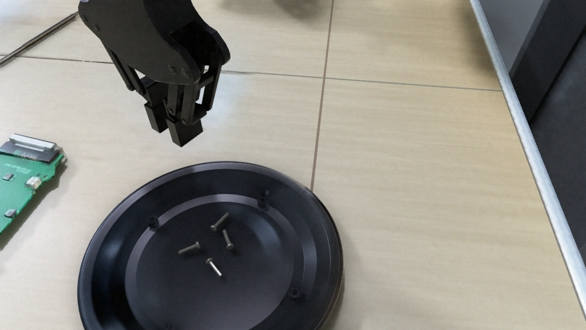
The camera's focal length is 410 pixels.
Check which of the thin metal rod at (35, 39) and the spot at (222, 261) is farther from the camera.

thin metal rod at (35, 39)

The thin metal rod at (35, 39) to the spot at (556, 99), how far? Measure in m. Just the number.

0.562

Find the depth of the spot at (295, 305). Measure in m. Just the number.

0.228

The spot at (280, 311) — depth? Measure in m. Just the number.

0.228

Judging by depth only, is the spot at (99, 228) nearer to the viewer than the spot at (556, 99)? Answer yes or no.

yes

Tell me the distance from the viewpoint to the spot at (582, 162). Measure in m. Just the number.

0.494

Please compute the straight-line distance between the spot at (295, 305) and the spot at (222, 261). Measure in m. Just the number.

0.053

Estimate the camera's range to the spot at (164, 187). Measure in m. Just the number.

0.277

